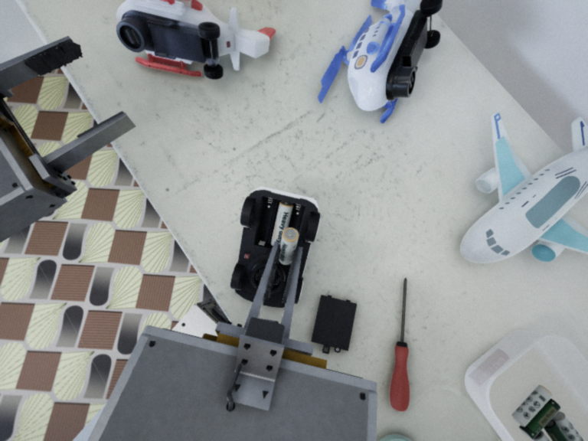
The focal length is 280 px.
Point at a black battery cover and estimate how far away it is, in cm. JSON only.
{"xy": [333, 310], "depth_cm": 33.4}
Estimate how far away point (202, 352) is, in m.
0.19
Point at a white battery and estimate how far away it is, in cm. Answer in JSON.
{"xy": [285, 259], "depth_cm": 26.5}
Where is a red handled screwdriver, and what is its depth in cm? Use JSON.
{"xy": [400, 374], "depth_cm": 31.3}
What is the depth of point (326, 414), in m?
0.18
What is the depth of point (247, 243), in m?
0.30
